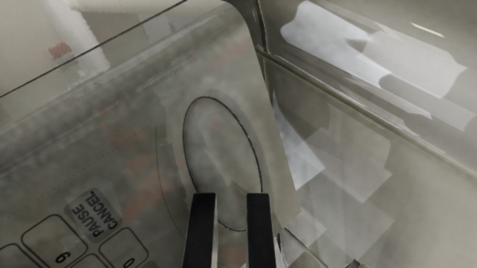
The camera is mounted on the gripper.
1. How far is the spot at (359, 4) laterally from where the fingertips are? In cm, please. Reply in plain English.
The arm's lateral step to align the jaws with the spot at (359, 4) is 3.4 cm right.
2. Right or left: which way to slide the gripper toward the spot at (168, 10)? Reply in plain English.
The lateral correction needed for the spot at (168, 10) is to the left.
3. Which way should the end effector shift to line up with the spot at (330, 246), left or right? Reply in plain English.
Horizontally, the spot at (330, 246) is offset from the gripper to the right.
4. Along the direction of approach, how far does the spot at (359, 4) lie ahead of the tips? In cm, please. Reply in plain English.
Along the gripper's pointing direction, the spot at (359, 4) lies ahead of the fingertips by 1.7 cm.
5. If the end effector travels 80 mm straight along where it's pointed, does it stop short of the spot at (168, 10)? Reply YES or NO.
NO
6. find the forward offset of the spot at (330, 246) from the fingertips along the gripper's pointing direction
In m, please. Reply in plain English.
Measured along the approach axis, the fingertips are short of the spot at (330, 246) by 0.056 m.
